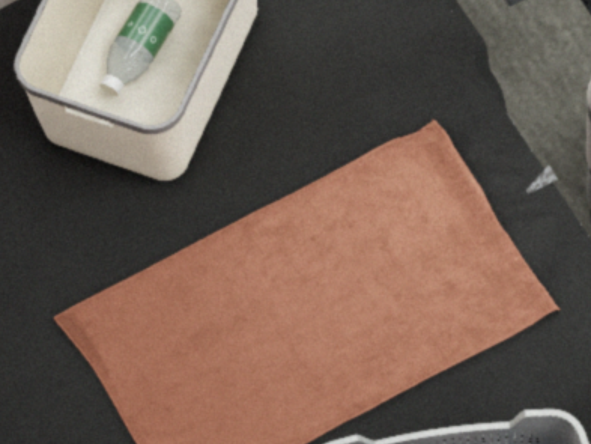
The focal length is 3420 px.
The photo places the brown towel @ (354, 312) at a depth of 4.7 m.
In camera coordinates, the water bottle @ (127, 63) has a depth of 4.8 m.
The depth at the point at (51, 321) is 4.7 m.
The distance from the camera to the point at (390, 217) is 4.8 m.
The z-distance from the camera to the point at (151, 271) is 4.7 m.
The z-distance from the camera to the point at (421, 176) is 4.8 m.
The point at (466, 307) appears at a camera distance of 4.7 m.
